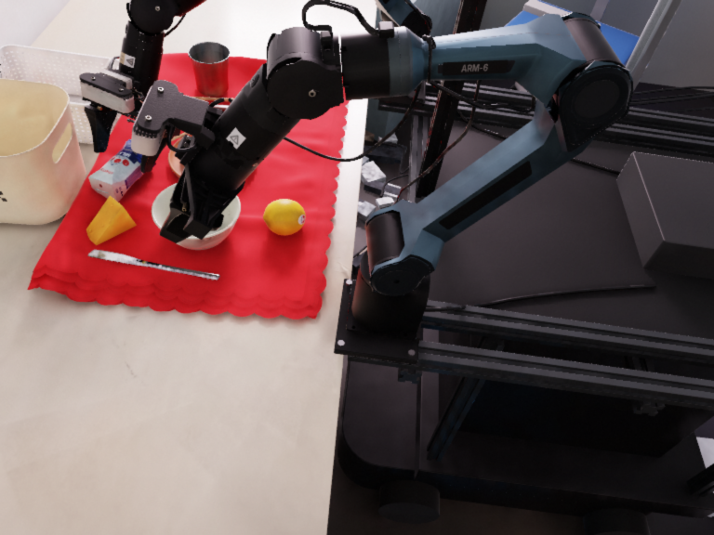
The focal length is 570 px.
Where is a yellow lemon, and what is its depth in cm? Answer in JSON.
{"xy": [292, 217], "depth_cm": 86.4}
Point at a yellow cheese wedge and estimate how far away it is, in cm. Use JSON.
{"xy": [115, 225], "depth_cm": 85.1}
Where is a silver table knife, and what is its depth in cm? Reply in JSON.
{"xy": [113, 256], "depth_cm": 83.4}
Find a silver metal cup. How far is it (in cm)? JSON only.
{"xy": [206, 66], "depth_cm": 105.7}
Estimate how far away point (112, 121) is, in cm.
91.9
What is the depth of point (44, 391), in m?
0.698
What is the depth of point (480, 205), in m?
0.612
